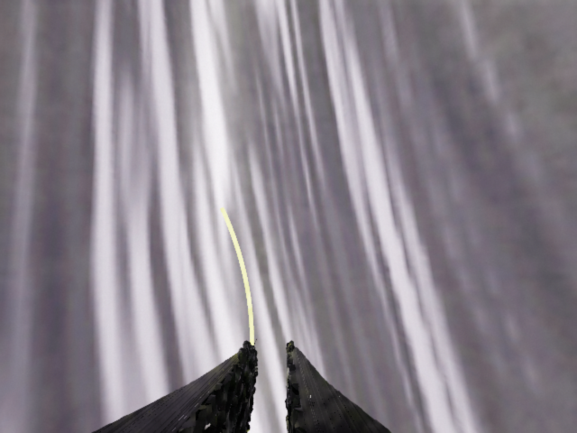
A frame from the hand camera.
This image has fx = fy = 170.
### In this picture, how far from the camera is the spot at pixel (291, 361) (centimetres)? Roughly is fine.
5

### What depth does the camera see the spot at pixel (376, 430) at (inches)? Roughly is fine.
1

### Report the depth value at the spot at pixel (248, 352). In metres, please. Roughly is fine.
0.06

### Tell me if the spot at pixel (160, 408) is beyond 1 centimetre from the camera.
Yes

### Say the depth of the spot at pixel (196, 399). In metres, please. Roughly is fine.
0.03

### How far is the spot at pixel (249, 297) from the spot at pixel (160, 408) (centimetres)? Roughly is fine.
12

